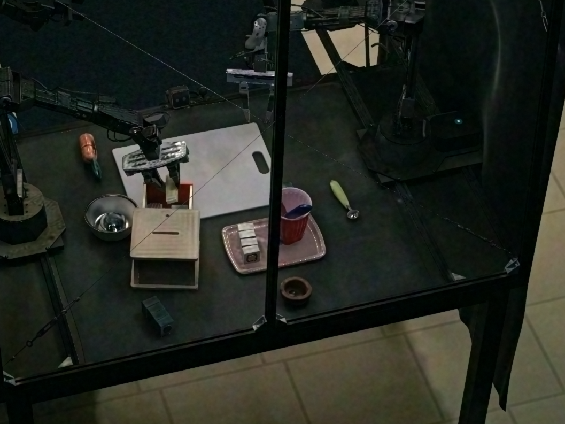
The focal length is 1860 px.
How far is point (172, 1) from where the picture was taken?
600.3cm

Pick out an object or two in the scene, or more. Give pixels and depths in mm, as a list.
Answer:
- small reddish brown bowl (299, 288): 4177 mm
- orange toy carrot (92, 152): 4417 mm
- green handled scoop (342, 197): 4367 mm

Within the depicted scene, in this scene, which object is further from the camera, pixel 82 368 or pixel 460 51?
pixel 460 51

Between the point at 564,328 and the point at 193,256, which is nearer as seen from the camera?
the point at 193,256

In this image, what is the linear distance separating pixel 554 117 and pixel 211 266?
2.843 feet

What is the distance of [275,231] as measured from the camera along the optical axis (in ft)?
12.669

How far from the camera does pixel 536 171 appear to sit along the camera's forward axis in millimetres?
3996

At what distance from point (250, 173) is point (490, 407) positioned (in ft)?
3.323

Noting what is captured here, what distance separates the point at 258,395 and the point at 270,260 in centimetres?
109.0

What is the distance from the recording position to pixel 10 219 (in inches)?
163.81

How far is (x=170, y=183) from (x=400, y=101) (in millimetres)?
591

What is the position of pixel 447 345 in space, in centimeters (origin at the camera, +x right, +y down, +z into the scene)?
(45.1, 36.4, 507.4)

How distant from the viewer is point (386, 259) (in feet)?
13.981

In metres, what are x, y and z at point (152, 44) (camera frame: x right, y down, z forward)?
(-0.409, -0.529, 5.861)

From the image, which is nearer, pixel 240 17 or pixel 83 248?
pixel 83 248

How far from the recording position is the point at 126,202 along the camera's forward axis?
4.300 m

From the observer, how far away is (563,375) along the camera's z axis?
5016mm

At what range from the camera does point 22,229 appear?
417.8cm
